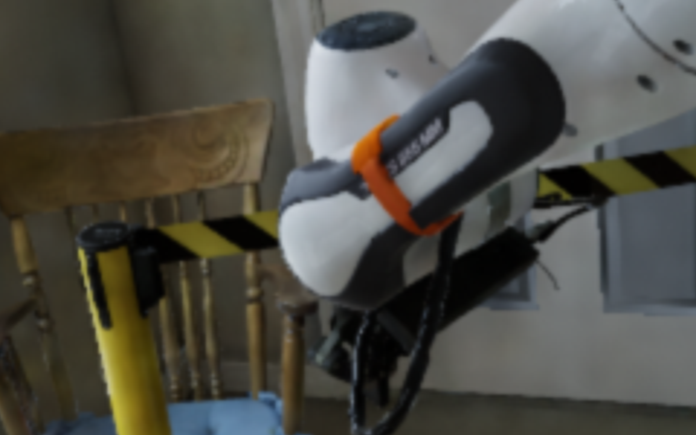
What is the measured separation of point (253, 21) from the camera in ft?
8.116

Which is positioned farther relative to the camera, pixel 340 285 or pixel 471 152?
pixel 340 285

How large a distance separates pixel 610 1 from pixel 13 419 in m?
1.484

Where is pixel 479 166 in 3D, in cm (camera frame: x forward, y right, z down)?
(62.3, 6.7, -2.6)

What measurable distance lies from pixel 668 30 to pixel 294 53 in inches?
76.76

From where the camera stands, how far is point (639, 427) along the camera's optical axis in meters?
2.594

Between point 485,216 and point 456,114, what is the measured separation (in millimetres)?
159

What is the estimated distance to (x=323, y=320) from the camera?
273.9cm

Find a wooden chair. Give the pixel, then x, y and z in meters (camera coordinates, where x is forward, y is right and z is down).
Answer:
(175,155), at (2.092, -0.300, -0.108)

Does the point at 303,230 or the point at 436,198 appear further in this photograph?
the point at 303,230

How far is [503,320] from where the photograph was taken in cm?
262.6

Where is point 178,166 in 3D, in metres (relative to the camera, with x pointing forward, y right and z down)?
(2.095, -0.295, -0.088)

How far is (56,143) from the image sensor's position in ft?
6.746

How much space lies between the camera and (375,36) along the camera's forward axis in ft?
2.612

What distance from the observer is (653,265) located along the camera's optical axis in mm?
2472

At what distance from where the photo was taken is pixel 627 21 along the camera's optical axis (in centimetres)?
55.7

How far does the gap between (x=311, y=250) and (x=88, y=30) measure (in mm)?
1834
